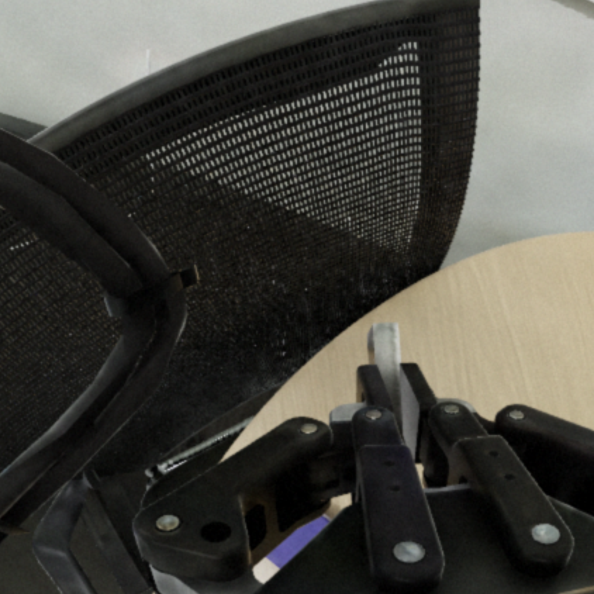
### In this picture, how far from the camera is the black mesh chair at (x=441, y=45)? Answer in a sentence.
Relative to the camera, the black mesh chair at (x=441, y=45) sits at a depth of 0.228 m.

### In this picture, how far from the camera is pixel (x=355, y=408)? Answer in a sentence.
Relative to the camera, pixel (x=355, y=408) sits at a depth of 0.135 m.

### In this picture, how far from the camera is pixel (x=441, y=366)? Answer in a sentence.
Relative to the camera, pixel (x=441, y=366) sits at a depth of 0.353 m.

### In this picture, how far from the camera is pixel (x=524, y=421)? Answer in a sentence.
Relative to the camera, pixel (x=524, y=421) sits at a depth of 0.110 m.

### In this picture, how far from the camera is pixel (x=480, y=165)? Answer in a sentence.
Relative to the camera, pixel (x=480, y=165) sits at a depth of 0.699 m.

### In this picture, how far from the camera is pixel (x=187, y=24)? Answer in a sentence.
Relative to the camera, pixel (x=187, y=24) sits at a depth of 0.692 m.

